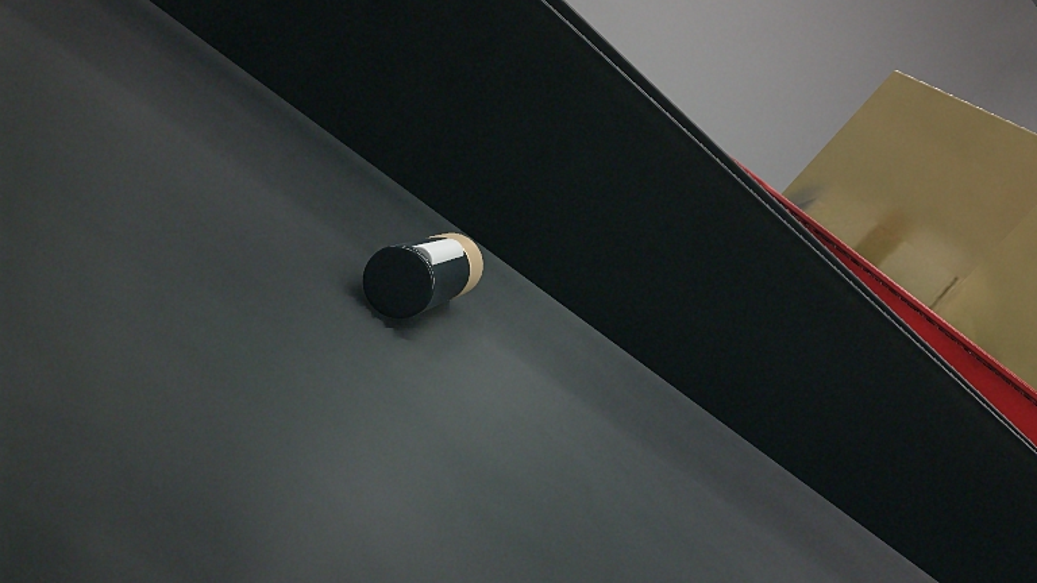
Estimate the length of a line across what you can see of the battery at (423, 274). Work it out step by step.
Physical span ≈ 1.3 cm
Opposite edges: (409, 241), (436, 304)
Span in pixels = sqrt((436 - 409)^2 + (304 - 241)^2) = 69 px
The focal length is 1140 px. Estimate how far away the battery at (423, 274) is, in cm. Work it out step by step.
Distance from the camera = focal length * physical span / span in pixels = 1140 * 1.3 / 69 = 21.5 cm
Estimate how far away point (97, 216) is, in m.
0.157
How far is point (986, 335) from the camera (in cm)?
118.2
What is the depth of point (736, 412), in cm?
41.7
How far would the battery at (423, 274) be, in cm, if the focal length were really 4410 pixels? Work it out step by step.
Distance from the camera = focal length * physical span / span in pixels = 4410 * 1.3 / 69 = 83.1 cm
